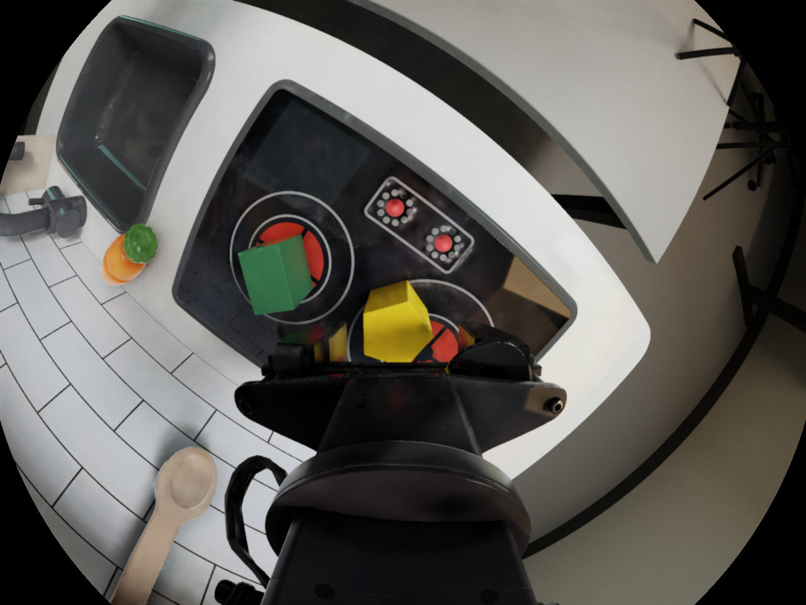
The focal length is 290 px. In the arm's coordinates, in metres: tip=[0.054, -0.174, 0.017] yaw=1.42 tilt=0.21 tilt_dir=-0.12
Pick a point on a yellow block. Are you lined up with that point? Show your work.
Yellow block: at (387, 340)
Where the gripper would land: (401, 329)
Gap right in the picture ≈ -0.007 m
Gap up in the picture ≈ -0.006 m
Picture right, in the arm's axes = (cos(yaw), sin(yaw)) = (cos(1.42), sin(1.42)) = (0.150, 0.989)
Picture up, in the arm's axes = (-sin(yaw), cos(yaw)) = (-0.989, 0.150)
Move = gap right * picture right + gap up * picture up = -0.007 * (0.150, 0.989) + (-0.006) * (-0.989, 0.150) = (0.005, -0.008) m
Goal = tip + move = (0.054, -0.174) + (0.005, -0.008) = (0.059, -0.182) m
Distance to move = sqrt(0.005^2 + (-0.008)^2) = 0.009 m
Lined up (within 0.02 m)? 0.009 < 0.02, so yes
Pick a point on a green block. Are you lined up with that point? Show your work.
Green block: at (271, 285)
Where the gripper would land: (401, 329)
Gap right in the picture ≈ -0.070 m
Gap up in the picture ≈ 0.026 m
Picture right, in the arm's axes = (cos(yaw), sin(yaw)) = (cos(1.42), sin(1.42)) = (0.150, 0.989)
Picture up, in the arm's axes = (-sin(yaw), cos(yaw)) = (-0.989, 0.150)
Move = gap right * picture right + gap up * picture up = -0.070 * (0.150, 0.989) + 0.026 * (-0.989, 0.150) = (-0.036, -0.065) m
Goal = tip + move = (0.054, -0.174) + (-0.036, -0.065) = (0.018, -0.239) m
Distance to move = sqrt((-0.036)^2 + (-0.065)^2) = 0.074 m
Lined up (within 0.02 m)? 0.074 >= 0.02, so no
